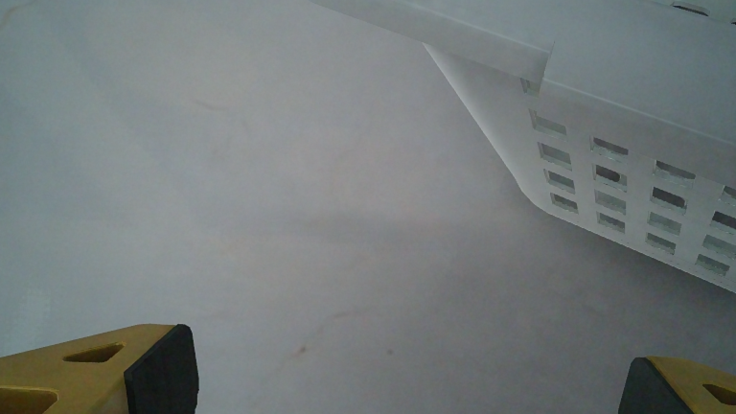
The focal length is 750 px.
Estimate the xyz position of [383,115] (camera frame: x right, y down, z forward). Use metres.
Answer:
(0.004, -0.026, 0.212)

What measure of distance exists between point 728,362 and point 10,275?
183 millimetres

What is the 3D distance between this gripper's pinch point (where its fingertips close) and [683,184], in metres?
0.055

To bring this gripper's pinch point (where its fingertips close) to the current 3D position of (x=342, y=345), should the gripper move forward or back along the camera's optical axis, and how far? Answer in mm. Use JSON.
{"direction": "forward", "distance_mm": 78}

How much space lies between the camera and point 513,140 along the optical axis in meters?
0.141

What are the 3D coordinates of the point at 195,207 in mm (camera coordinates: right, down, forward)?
(-48, 0, 207)

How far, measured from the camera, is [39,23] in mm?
259

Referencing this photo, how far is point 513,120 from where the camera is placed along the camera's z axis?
131mm

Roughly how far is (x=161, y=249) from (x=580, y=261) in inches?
4.30

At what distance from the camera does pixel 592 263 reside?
7.00 inches

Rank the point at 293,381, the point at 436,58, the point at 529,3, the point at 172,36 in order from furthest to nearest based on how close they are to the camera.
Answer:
the point at 172,36
the point at 293,381
the point at 436,58
the point at 529,3

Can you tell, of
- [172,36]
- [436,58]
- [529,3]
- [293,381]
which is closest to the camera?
[529,3]

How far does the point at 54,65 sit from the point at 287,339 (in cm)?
13.2

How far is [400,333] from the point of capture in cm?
17.8

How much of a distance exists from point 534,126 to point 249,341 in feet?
0.303

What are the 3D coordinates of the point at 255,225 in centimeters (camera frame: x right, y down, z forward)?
(-3.0, 0.5, 20.1)

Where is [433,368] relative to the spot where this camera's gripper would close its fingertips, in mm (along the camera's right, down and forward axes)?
(10, 16, 72)

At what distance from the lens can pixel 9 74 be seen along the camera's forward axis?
249 millimetres

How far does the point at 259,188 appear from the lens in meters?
0.207

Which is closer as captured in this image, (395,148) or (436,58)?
(436,58)

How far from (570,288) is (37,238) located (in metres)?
0.146

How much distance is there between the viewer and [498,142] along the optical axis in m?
0.147

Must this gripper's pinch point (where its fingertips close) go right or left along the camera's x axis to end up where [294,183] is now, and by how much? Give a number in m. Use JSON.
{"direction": "left", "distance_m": 0.025}

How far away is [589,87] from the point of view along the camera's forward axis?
0.241ft

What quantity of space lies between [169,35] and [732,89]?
205 mm

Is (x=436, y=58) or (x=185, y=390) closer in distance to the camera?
(x=185, y=390)

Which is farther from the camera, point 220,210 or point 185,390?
point 220,210
